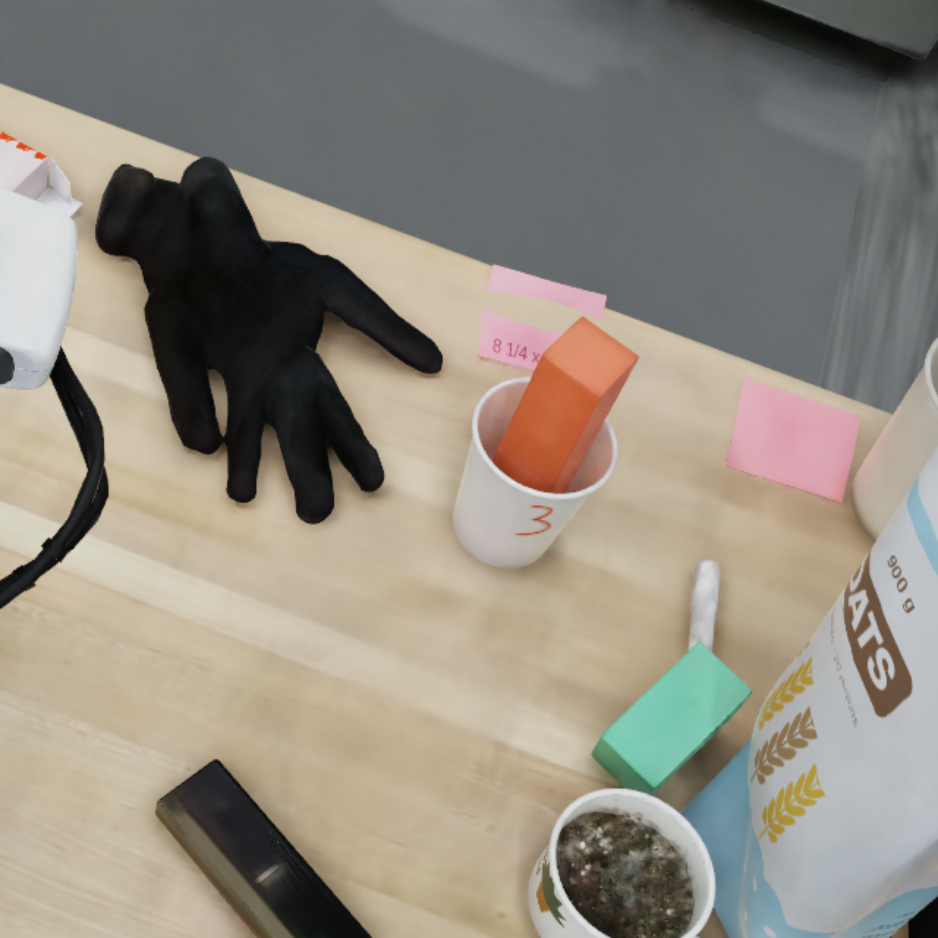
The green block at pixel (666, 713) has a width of 4 centimetres.
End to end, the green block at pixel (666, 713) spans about 8 centimetres.
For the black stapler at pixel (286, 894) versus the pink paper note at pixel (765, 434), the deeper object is the pink paper note.
